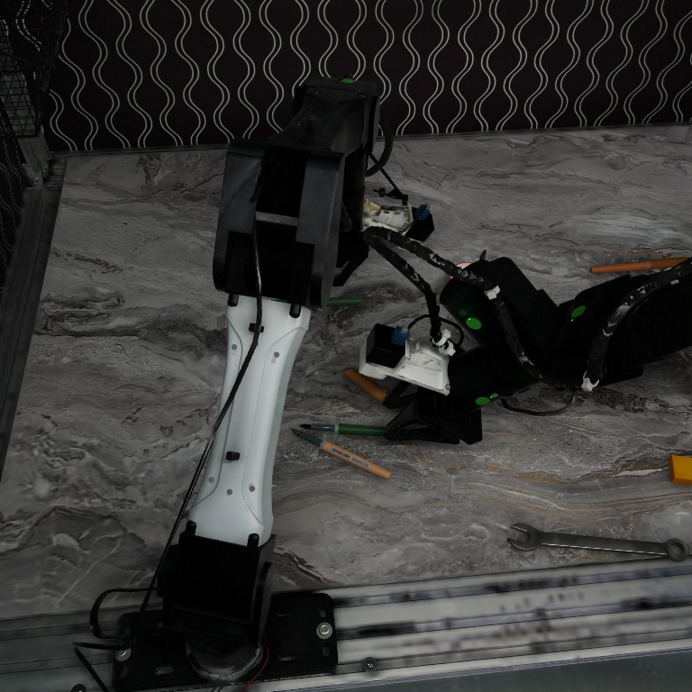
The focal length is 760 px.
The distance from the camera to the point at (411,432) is 79.6 cm.
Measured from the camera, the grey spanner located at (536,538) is 76.5 cm away.
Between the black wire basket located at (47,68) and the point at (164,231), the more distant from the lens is the point at (164,231).
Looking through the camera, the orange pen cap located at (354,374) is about 88.3 cm away.
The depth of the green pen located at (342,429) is 83.8 cm.
